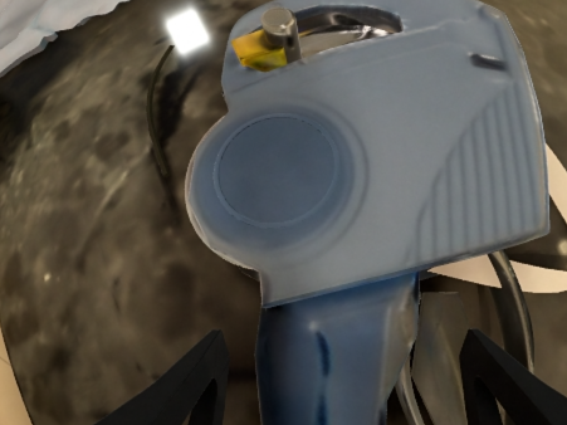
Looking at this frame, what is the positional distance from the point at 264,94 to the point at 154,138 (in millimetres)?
80

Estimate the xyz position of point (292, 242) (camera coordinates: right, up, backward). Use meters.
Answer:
(0.003, -0.009, -0.111)

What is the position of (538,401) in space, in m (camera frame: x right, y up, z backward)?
(0.053, -0.039, -0.054)

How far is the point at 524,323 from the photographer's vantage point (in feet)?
0.34

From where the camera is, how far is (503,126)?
0.373 ft

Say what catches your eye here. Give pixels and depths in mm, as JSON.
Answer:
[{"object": "blue price labeller", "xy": [342, 91], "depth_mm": 126}]

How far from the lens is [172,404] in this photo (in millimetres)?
69

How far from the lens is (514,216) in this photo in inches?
4.05

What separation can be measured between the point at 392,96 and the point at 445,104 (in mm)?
20

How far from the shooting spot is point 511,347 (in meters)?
0.11

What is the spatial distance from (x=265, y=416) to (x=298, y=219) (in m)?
0.07

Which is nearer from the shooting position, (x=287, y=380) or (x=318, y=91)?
(x=287, y=380)

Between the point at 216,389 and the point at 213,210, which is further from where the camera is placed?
the point at 213,210

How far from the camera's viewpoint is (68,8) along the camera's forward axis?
24.3 cm

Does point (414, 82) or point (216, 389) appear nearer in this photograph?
point (216, 389)

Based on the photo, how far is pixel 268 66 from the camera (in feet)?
0.46

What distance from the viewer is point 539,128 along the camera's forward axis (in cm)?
11.2

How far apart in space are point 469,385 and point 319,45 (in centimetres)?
14.6
